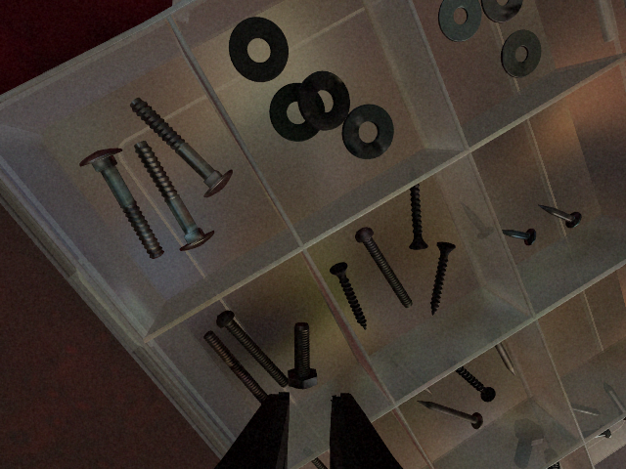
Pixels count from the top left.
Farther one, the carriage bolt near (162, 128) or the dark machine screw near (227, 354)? The dark machine screw
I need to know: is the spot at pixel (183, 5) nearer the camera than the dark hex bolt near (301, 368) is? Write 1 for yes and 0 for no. 1
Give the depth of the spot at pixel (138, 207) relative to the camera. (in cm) 10.3 cm
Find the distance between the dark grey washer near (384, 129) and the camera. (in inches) 4.4 in
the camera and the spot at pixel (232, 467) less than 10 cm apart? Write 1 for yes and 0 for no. 1
